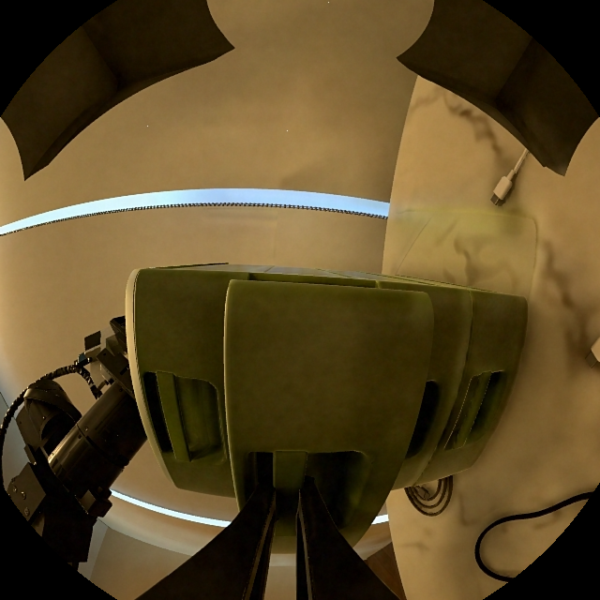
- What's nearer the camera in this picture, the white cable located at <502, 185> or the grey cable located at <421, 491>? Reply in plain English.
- That's the white cable.
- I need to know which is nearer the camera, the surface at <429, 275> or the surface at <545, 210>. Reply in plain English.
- That would be the surface at <545, 210>.
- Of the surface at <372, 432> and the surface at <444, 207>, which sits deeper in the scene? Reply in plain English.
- The surface at <444, 207> is deeper.
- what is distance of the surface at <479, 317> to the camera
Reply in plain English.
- Its depth is about 11.1 cm.
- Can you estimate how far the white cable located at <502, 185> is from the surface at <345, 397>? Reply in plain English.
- roughly 19.8 cm
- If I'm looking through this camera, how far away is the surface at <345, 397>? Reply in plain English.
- It's 6.2 cm away.
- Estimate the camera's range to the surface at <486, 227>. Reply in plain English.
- Maybe 16.2 cm.
